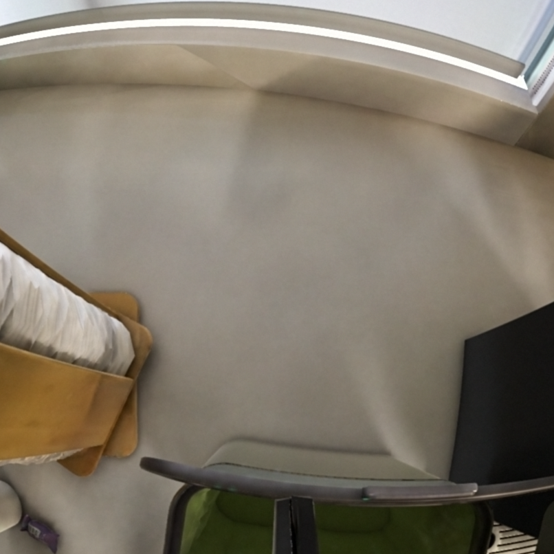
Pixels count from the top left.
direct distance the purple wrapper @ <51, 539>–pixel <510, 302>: 76.7 cm
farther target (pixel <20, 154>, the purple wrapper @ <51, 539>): pixel <20, 154>
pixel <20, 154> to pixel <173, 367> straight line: 53.4 cm
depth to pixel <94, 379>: 31.4 cm
